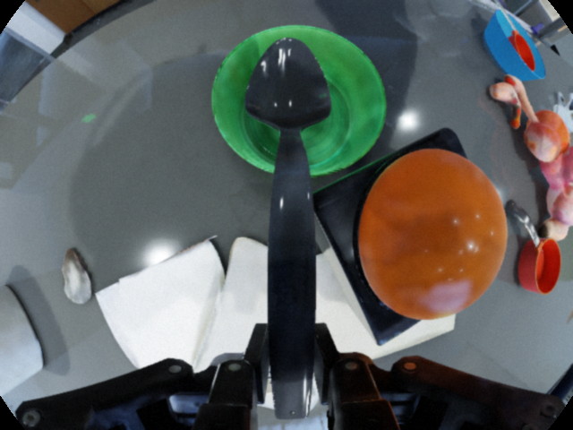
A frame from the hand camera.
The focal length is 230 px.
<question>The spot at 421,147 is how far from the camera?</question>
<answer>The spot at 421,147 lies at roughly 11.0cm from the camera.</answer>
<question>The spot at 210,278 is how far from the camera?</question>
<answer>The spot at 210,278 lies at roughly 18.3cm from the camera.</answer>
<question>The red measuring cup @ 533,274 is how far from the camera?</question>
<answer>The red measuring cup @ 533,274 lies at roughly 16.0cm from the camera.</answer>
<question>The orange dome @ 381,242 is how far from the camera?</question>
<answer>The orange dome @ 381,242 lies at roughly 8.8cm from the camera.</answer>
<question>The napkin @ 148,307 is how far from the camera?</question>
<answer>The napkin @ 148,307 lies at roughly 18.3cm from the camera.</answer>
